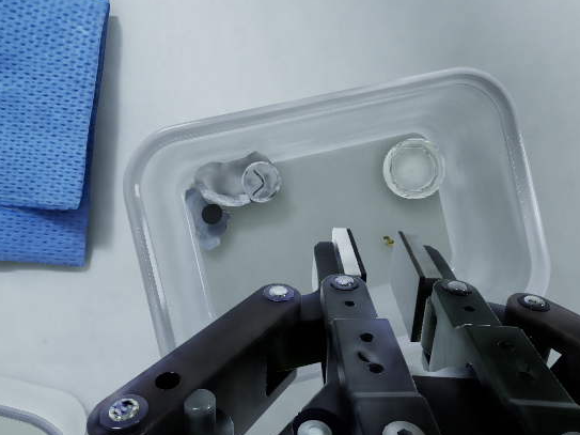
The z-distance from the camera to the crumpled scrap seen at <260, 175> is 224 mm.
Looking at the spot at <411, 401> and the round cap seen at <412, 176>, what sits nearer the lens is the spot at <411, 401>.
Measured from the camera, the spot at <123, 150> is 231 mm away.
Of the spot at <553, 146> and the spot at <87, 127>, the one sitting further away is the spot at <553, 146>.
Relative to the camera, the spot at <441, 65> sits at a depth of 250 mm.
